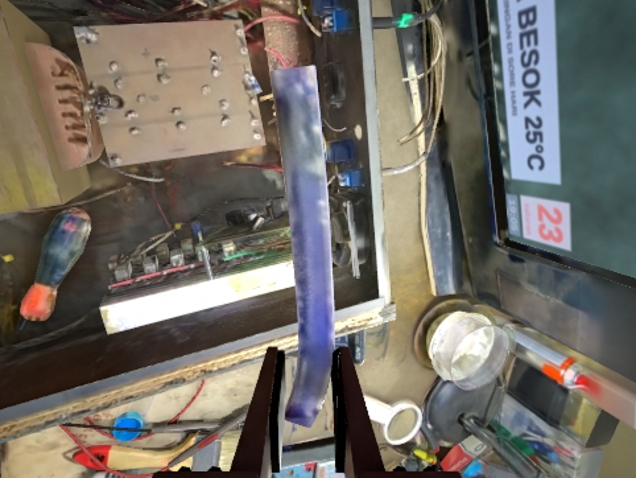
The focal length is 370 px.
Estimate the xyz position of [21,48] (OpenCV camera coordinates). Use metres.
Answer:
(-0.195, -0.125, 0.238)

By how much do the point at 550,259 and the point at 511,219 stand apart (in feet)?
0.181

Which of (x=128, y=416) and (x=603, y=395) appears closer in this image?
(x=128, y=416)

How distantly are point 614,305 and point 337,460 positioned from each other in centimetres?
34.8

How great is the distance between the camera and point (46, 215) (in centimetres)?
34.3

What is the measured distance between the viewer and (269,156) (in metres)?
0.406

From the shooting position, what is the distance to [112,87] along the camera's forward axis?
0.884 ft

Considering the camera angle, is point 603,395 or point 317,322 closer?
point 317,322

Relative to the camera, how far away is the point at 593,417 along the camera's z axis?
550mm

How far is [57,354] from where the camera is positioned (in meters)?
0.340

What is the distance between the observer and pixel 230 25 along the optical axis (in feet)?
0.942

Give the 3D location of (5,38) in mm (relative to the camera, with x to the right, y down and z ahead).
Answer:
(-191, -123, 221)

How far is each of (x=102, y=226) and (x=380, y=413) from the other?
1.513ft

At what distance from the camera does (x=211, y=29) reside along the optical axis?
0.283 m

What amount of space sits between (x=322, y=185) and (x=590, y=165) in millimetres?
286

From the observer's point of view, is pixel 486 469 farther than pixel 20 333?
Yes

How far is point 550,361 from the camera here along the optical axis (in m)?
0.571
